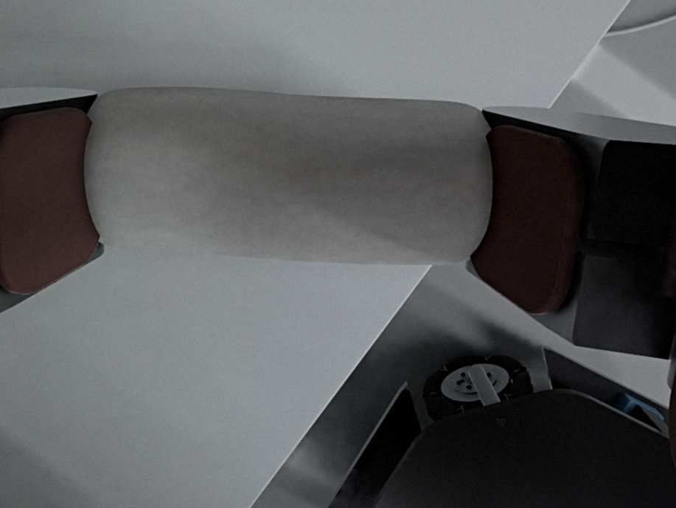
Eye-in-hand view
Input: Which is at less depth: the spot at pixel x=119, y=481 or the spot at pixel x=83, y=2?
1) the spot at pixel x=119, y=481
2) the spot at pixel x=83, y=2
Output: 2
Input: How far does the spot at pixel x=433, y=235 lie from the point of view of this shot?
1) 8.3 cm
2) 13.0 cm
3) 5.3 cm
Output: 2
Input: The spot at pixel x=672, y=351 — depth?
1) 10.4 cm
2) 7.0 cm
Output: 1
